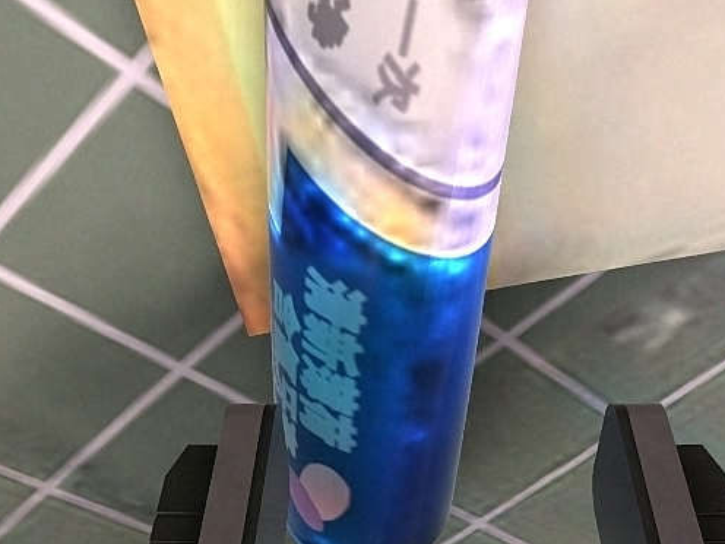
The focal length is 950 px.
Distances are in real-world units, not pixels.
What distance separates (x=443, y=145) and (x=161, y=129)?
60 mm

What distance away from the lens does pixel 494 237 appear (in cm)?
17.6

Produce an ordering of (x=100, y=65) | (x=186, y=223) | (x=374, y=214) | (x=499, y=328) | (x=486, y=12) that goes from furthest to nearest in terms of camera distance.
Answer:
(x=499, y=328) > (x=186, y=223) > (x=100, y=65) > (x=374, y=214) > (x=486, y=12)

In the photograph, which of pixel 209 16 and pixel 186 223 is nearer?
pixel 209 16

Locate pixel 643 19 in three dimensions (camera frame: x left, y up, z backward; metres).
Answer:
(-0.045, 0.040, -0.149)

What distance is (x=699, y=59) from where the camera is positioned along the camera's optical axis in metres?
0.155

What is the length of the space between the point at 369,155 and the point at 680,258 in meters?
0.093

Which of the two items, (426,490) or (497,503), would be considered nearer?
(426,490)

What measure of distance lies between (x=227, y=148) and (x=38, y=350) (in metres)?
0.063

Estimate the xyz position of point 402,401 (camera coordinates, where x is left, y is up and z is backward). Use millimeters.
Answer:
(-6, -20, -150)

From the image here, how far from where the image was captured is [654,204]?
0.174m

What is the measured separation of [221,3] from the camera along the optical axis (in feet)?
0.462

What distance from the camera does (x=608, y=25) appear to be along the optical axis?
149 millimetres

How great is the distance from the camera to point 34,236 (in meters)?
0.171

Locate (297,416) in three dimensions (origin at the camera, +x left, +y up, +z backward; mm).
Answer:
(11, -25, -163)

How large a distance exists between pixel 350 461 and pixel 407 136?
0.212ft

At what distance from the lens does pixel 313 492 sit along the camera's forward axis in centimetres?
17.2

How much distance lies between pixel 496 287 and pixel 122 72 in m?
0.080

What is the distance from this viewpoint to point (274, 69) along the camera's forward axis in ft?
0.436

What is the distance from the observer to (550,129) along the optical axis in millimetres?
161

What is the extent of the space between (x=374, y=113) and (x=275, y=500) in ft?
0.173

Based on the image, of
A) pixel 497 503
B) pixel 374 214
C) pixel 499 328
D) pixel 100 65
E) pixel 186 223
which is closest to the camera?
pixel 374 214

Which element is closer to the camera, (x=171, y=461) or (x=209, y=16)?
(x=209, y=16)
